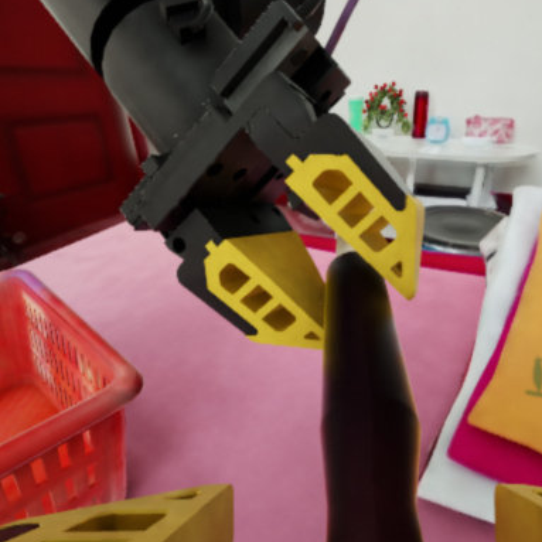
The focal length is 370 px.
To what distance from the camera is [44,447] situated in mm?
190

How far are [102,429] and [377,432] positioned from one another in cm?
17.9

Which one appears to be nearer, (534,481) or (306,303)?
(306,303)

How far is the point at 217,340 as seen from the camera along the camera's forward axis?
1.251 ft

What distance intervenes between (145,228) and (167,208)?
0.026 metres

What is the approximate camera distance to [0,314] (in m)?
0.338

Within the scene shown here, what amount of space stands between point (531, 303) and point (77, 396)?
32.6 cm

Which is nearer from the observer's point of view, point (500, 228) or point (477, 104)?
point (500, 228)

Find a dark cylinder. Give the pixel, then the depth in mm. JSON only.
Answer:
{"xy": [375, 470], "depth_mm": 71}

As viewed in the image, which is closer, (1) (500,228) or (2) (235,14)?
(2) (235,14)

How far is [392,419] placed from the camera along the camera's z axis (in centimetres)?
7.8

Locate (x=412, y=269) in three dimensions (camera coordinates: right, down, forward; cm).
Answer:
(5.0, -0.1, 12.0)

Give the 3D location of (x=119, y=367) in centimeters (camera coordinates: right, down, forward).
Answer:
(-7.6, 5.1, 22.2)

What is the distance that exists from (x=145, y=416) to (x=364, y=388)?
265 mm

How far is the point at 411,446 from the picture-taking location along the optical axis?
7.6 centimetres

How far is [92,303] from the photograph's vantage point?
46.7 cm

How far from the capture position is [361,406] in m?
0.081

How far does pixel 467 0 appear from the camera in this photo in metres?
1.381
